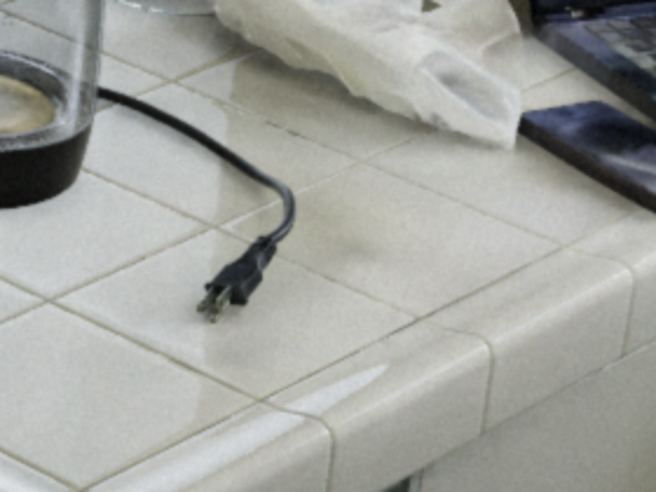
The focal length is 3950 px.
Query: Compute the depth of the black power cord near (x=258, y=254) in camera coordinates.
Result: About 2.27 m.
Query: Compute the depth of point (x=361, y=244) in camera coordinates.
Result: About 2.37 m.
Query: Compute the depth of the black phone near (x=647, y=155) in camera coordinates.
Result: About 2.51 m.
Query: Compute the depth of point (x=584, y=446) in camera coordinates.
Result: About 2.40 m.
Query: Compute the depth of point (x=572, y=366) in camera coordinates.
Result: About 2.35 m.
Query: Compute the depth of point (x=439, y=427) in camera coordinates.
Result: About 2.24 m.
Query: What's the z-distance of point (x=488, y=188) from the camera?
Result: About 2.47 m.
